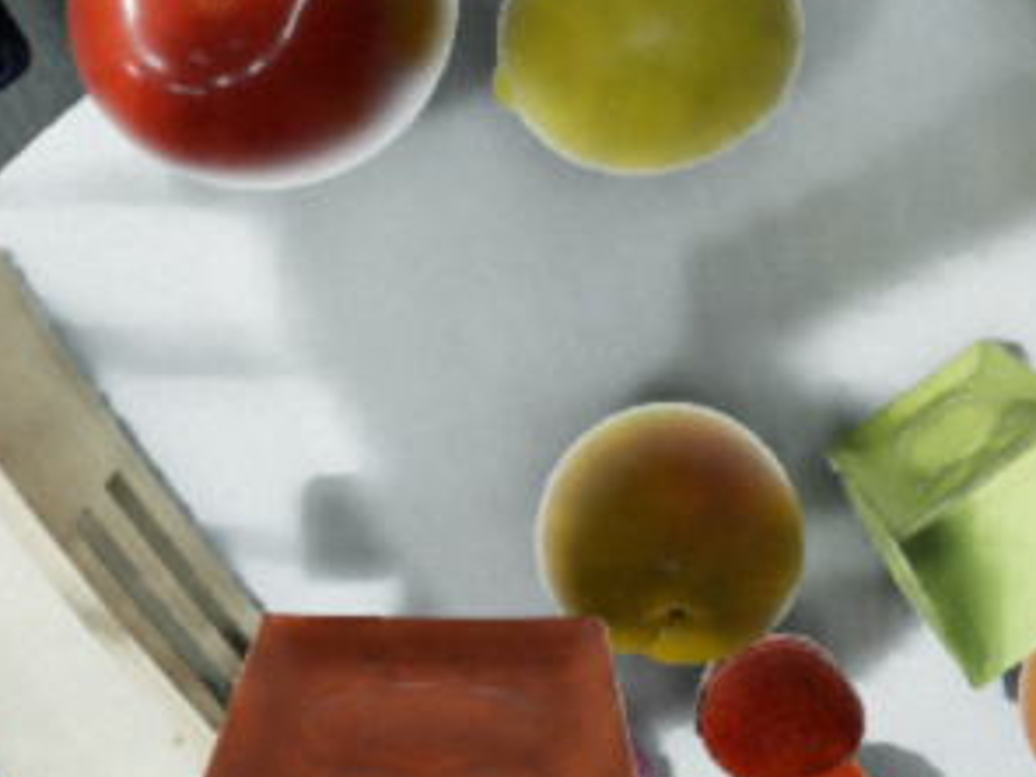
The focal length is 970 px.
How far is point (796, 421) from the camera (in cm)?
23.9
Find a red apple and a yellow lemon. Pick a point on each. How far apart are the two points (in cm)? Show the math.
Red apple: at (250, 19), depth ≈ 14.6 cm
Yellow lemon: at (670, 68), depth ≈ 16.2 cm
Difference across the image ≈ 7.0 cm
Depth difference = 16.2 - 14.6 = 1.6 cm
Straight-line distance = sqrt(difference across the image^2 + depth difference^2) = sqrt(7.0^2 + 1.6^2) = 7.2 cm
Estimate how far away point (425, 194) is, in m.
0.22
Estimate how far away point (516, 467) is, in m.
0.24
